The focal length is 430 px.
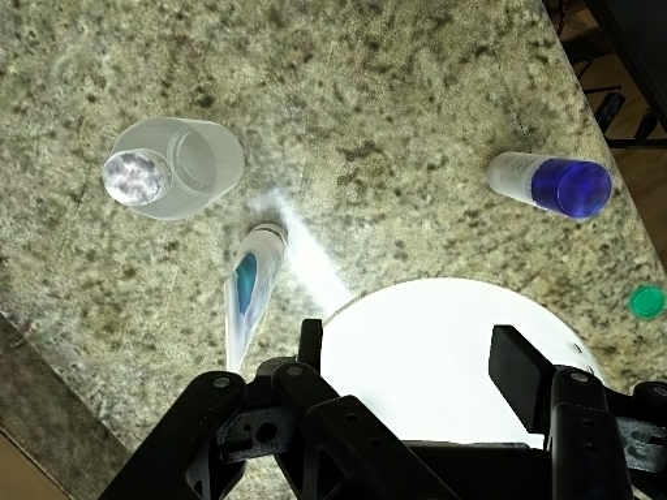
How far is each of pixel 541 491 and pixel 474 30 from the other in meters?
0.364

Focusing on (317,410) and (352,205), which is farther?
(352,205)

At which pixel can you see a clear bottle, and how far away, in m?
(196, 160), 0.249 m

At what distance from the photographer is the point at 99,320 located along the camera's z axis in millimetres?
407

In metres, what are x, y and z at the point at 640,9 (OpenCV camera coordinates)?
(0.320, -0.251, 0.449)

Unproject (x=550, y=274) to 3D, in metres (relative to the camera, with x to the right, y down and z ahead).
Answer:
(0.207, 0.023, 0.411)

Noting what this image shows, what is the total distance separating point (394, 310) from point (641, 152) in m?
1.114

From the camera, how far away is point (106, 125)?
363 millimetres

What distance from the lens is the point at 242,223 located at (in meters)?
0.388

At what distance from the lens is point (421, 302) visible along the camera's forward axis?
0.545m

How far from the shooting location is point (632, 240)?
1.331 ft

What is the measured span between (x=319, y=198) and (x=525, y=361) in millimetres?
273

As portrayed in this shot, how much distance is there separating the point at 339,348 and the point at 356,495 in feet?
1.677

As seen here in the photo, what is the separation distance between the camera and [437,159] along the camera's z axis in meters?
0.380

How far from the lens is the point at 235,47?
35.2 centimetres

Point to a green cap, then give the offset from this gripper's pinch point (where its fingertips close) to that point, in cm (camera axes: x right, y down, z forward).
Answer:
(653, 302), offset (28.5, 1.7, 25.1)

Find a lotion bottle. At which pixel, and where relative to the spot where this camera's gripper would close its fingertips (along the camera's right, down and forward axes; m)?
(517, 167), offset (0.113, -0.097, 0.159)

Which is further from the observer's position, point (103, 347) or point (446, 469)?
point (103, 347)

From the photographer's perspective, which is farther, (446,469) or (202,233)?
(202,233)

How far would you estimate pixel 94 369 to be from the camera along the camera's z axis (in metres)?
0.419
